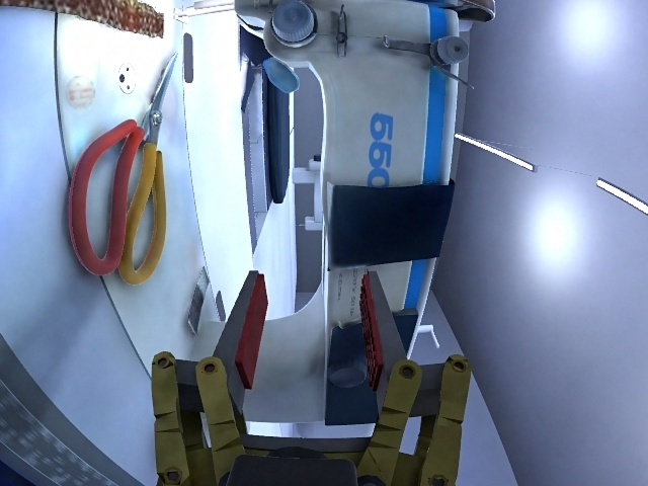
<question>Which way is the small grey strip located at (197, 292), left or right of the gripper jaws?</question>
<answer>Left</answer>
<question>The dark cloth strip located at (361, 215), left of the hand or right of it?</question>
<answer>Right</answer>
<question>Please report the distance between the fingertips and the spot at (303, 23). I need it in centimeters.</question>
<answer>13.2 centimeters</answer>
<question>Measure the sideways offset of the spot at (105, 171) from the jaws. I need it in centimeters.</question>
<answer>Left: 13.1 centimeters</answer>
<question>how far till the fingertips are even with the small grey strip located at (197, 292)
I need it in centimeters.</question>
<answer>11.3 centimeters</answer>
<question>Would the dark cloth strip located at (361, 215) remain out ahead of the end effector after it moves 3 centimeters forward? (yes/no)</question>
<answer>Yes</answer>
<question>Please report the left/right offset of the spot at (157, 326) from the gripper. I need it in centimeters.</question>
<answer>Left: 13.4 centimeters</answer>
